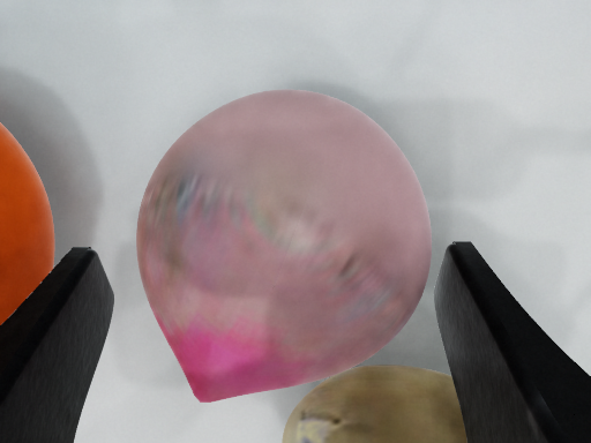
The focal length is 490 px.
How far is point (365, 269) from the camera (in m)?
0.100
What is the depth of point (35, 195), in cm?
12.3
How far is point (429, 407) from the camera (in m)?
0.130
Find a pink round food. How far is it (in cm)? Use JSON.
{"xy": [261, 265], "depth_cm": 9.5}
